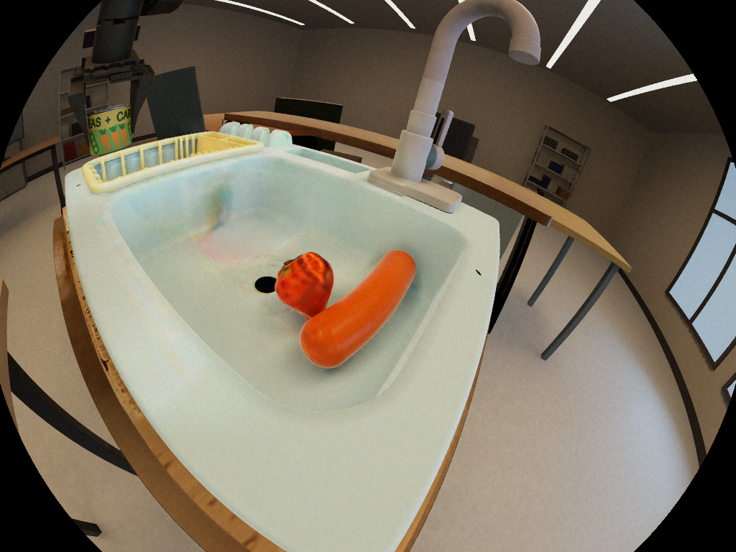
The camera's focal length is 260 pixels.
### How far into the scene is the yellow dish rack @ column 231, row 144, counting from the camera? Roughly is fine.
It's 9 inches away.

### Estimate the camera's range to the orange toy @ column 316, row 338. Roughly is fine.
It's roughly 5 inches from the lens.

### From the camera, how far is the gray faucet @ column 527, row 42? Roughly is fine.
Roughly 4 inches from the viewpoint.

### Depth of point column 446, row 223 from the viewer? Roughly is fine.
About 7 inches.

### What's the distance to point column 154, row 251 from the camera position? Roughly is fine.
Maybe 7 inches.

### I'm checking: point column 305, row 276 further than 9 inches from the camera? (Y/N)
N

